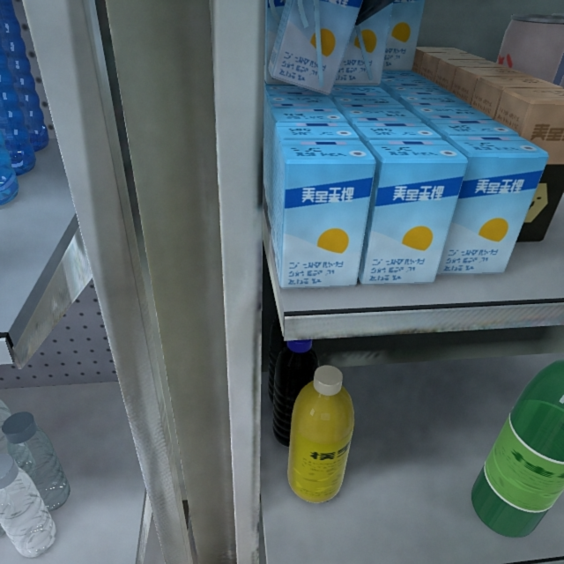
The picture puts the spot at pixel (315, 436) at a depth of 51.0 centimeters.
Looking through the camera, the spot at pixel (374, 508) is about 59.0 centimeters away.
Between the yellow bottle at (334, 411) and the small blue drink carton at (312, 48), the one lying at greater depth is the yellow bottle.
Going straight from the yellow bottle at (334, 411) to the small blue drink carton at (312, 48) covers 36.4 centimeters.
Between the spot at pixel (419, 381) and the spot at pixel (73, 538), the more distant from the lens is the spot at pixel (419, 381).
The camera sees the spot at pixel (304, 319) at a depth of 26.9 centimeters.
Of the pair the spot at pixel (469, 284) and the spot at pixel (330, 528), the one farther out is the spot at pixel (330, 528).
